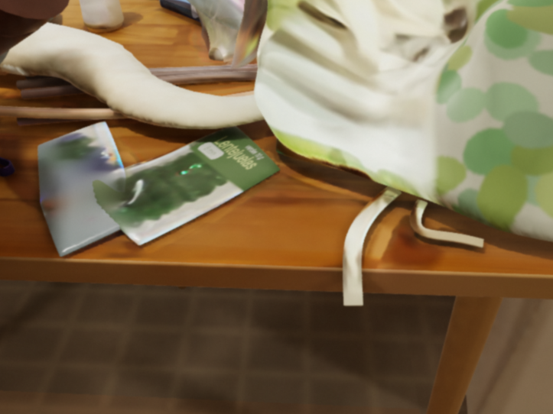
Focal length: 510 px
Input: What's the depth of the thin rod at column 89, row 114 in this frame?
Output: 454 mm
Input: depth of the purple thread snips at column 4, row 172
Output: 407 mm
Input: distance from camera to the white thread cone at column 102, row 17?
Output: 606 mm
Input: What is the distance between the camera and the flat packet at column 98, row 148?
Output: 428 mm
